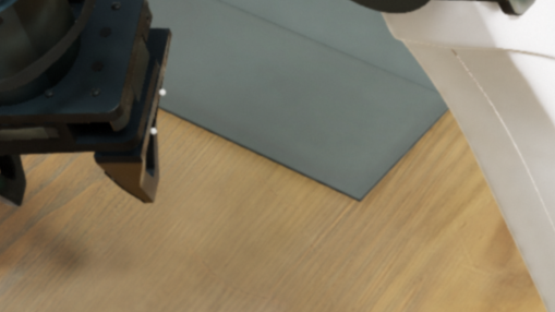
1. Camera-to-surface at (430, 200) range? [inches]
41.5 in
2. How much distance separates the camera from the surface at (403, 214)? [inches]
41.4 in
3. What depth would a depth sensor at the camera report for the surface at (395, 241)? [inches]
40.9 in
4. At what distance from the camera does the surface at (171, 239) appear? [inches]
41.9 in
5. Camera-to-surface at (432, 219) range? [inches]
41.2 in
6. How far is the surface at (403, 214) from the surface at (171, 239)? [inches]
4.4 in
